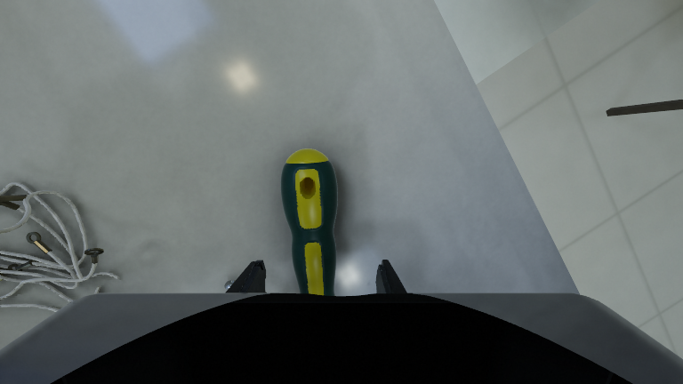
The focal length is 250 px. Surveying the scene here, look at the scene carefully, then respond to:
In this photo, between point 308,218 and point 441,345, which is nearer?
point 441,345

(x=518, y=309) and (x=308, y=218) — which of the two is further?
(x=308, y=218)

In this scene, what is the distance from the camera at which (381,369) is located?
18 mm

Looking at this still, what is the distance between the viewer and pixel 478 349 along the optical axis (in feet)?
0.06

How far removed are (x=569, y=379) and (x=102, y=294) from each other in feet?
0.11

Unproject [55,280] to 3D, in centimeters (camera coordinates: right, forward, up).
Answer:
(-15.8, 14.0, -4.9)

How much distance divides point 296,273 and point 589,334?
0.14 m

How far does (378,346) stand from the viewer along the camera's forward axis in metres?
0.02

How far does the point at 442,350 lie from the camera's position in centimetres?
1.8

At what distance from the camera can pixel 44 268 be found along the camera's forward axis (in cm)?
14.7

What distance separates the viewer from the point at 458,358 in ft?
0.06

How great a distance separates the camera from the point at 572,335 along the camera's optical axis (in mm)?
13

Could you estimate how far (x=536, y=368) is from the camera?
0.059 feet

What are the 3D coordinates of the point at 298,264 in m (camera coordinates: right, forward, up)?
(-0.023, 0.138, -0.039)

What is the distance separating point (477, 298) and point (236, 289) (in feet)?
0.32
